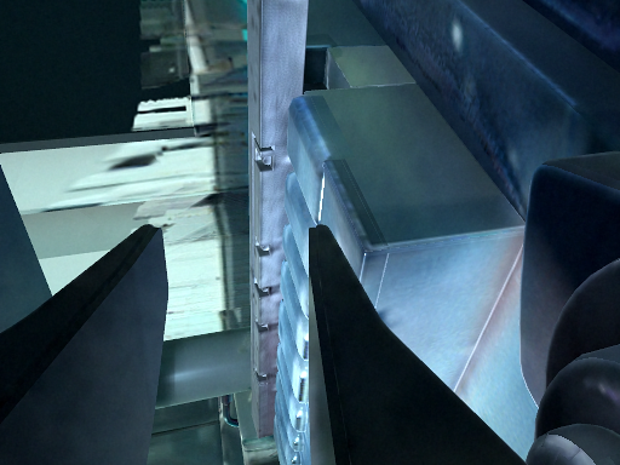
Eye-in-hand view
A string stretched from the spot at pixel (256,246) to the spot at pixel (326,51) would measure 6.7 cm.
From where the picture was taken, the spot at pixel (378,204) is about 10.3 cm away.
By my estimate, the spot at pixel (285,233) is 15.7 cm from the camera.
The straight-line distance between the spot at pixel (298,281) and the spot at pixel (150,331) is 7.3 cm.
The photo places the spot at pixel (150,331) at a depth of 7.5 cm.
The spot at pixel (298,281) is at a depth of 14.5 cm.
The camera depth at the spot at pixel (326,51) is 15.0 cm.
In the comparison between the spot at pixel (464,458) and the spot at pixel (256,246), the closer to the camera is the spot at pixel (464,458).
